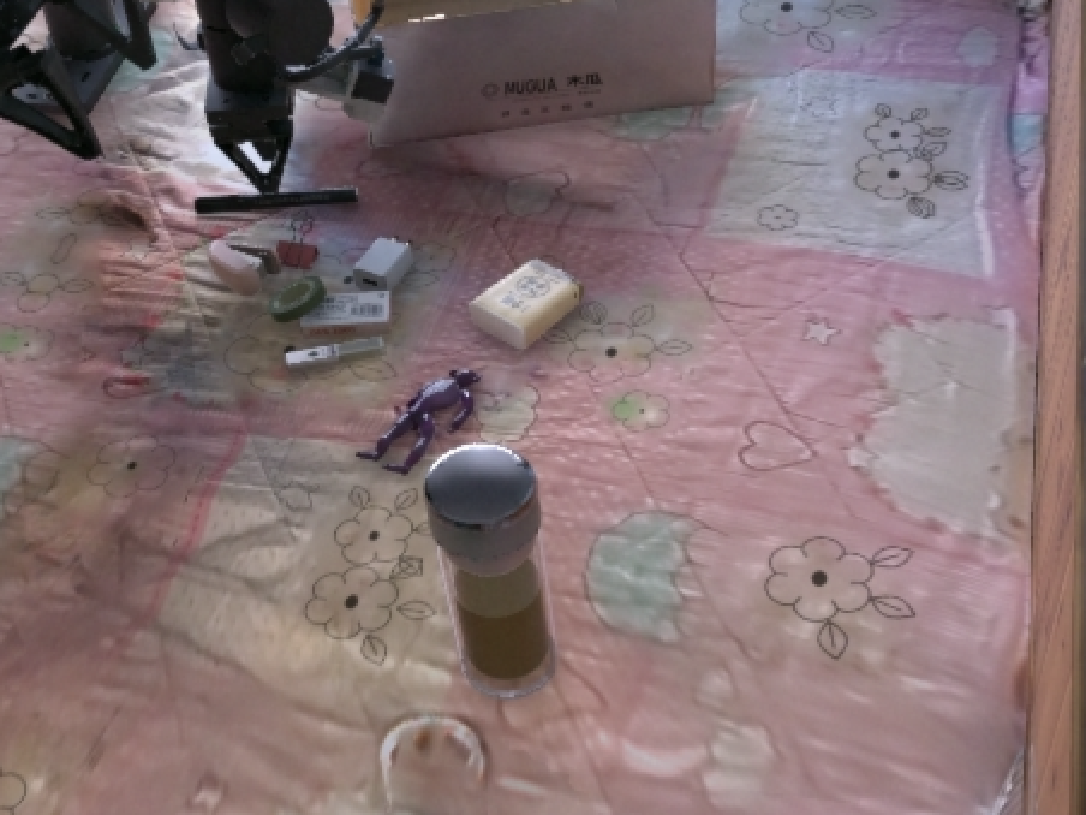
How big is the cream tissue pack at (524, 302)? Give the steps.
Actual size ≈ 7.8 cm
Opposite edges: (488, 333), (562, 271)
Size in pixels = √((562 − 488)² + (333 − 271)²) = 97 px
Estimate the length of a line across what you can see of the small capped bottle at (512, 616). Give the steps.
Actual size ≈ 6.3 cm
Opposite edges: (452, 626), (552, 610)
Size in pixels = √((552 − 452)² + (626 − 610)²) = 101 px
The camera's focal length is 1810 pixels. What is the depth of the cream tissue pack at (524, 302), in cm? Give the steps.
Depth = focal length × actual size / size in pixels = 1810 × 7.8 / 97 = 145.5 cm
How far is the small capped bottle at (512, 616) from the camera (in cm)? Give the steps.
Depth = focal length × actual size / size in pixels = 1810 × 6.3 / 101 = 112.9 cm
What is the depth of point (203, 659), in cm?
120.3
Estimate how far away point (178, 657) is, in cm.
120.5
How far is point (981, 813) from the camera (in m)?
1.105
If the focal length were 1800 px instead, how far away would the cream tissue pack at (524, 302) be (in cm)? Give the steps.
Depth = focal length × actual size / size in pixels = 1800 × 7.8 / 97 = 144.7 cm
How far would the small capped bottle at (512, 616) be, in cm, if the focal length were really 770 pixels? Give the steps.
Depth = focal length × actual size / size in pixels = 770 × 6.3 / 101 = 48.0 cm
